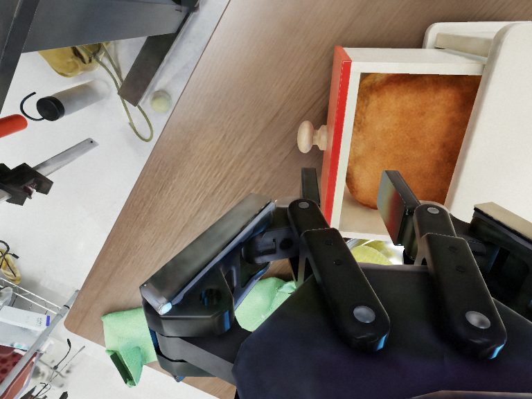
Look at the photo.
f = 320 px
Prompt: narrower than 0.1 meters, the tennis ball near (165, 104)?
Response: Yes.

Prompt: Please compute the straight-line distance between the flask near (52, 107) and the tennis ball near (165, 104). Answer in m.
Response: 0.281 meters.

Prompt: please estimate depth for the tennis ball near (165, 104)
Answer in m.
Response: 0.934 meters.

